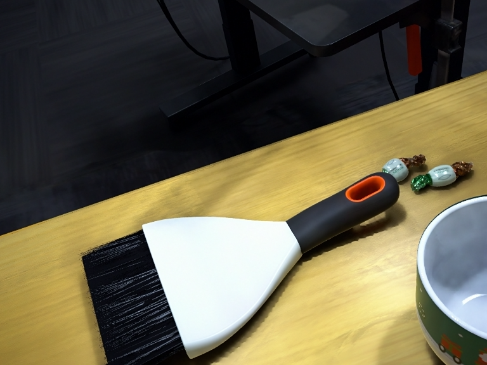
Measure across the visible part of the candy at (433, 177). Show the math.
Physical span: about 5.6 cm
Edges: (411, 183), (471, 168)
Span in pixels = sqrt((471 - 411)^2 + (183 - 168)^2) = 62 px
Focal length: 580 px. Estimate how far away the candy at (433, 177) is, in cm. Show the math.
Depth = focal length * physical span / span in pixels = 580 * 5.6 / 62 = 52.4 cm
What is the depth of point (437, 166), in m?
0.544
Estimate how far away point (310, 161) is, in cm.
59.9
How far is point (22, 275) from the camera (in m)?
0.555
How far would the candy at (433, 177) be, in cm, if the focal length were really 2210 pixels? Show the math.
Depth = focal length * physical span / span in pixels = 2210 * 5.6 / 62 = 199.6 cm
